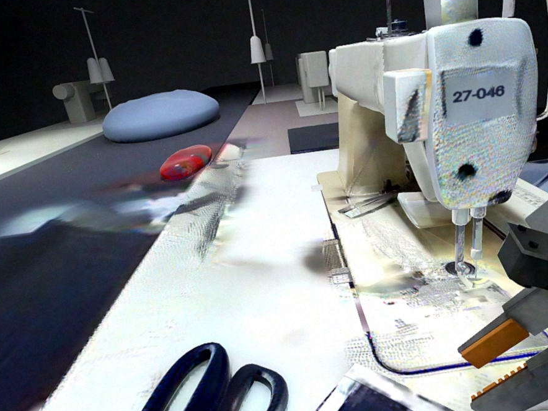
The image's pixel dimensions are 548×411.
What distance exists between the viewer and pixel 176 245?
512mm

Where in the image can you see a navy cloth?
(309,139)

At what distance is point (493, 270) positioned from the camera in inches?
13.57

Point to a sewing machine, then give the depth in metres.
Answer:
[393, 250], 0.408 metres

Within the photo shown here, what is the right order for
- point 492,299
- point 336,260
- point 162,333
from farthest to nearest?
point 336,260 > point 162,333 > point 492,299

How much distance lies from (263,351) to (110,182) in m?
0.742

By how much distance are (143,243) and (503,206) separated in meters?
0.489

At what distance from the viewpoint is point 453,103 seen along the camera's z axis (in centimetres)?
23.2

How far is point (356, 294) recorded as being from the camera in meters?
0.349

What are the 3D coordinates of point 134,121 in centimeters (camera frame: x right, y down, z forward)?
(-47.1, -29.1, 136.4)

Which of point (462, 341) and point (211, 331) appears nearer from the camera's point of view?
point (462, 341)

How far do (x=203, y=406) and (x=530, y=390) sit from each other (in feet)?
0.603

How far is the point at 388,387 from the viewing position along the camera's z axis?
246 millimetres

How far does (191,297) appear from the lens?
1.283 ft

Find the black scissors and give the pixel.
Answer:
(225, 395)

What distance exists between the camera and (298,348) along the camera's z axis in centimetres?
30.0

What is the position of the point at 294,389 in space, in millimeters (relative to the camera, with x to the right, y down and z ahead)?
(14, 124, 264)

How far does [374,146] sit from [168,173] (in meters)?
0.478

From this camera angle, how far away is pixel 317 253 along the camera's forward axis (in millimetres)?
432

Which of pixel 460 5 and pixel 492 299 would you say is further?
pixel 492 299
